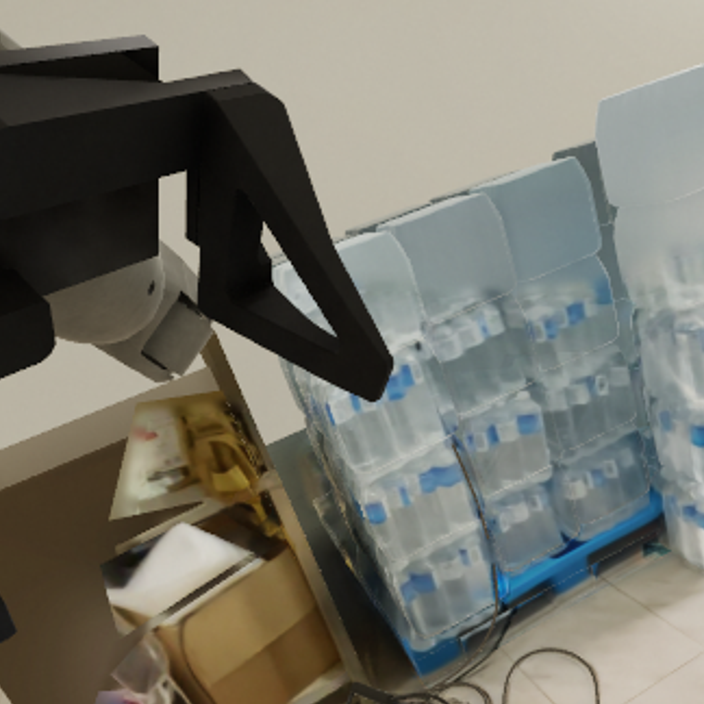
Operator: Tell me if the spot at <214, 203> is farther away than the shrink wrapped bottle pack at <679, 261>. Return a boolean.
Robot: False
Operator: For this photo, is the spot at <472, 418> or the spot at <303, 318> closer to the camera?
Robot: spot at <303, 318>
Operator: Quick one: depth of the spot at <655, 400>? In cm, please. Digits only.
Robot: 165.7
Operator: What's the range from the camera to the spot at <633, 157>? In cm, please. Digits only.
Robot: 143.4
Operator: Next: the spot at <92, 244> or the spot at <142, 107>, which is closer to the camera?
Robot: spot at <142, 107>
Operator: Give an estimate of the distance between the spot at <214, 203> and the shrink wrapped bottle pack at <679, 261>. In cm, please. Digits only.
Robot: 145.8
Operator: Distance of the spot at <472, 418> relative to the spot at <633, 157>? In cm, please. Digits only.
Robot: 68.4
